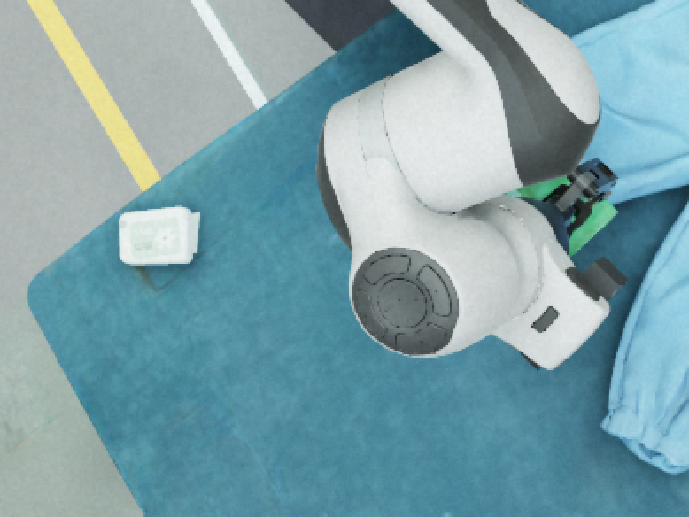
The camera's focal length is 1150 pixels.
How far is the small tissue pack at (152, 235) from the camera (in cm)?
120.8
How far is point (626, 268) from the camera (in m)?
1.092
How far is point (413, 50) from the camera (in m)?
1.145
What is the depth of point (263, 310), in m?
1.183
